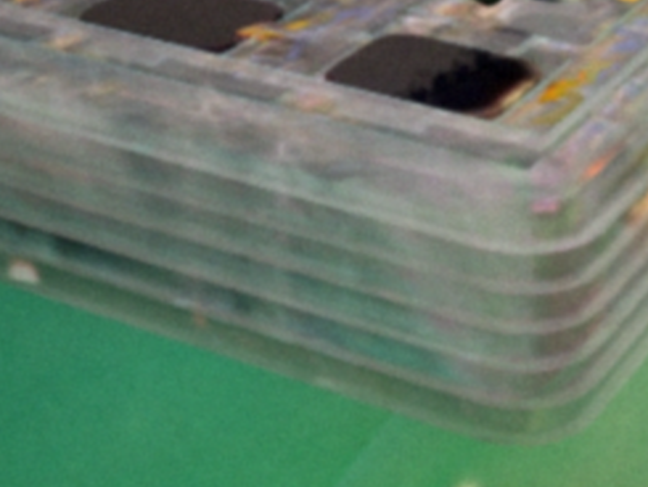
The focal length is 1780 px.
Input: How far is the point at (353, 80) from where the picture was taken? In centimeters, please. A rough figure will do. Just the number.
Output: 41
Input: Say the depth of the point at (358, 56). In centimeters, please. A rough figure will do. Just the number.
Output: 42
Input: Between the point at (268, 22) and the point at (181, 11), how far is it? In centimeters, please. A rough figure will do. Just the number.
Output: 2
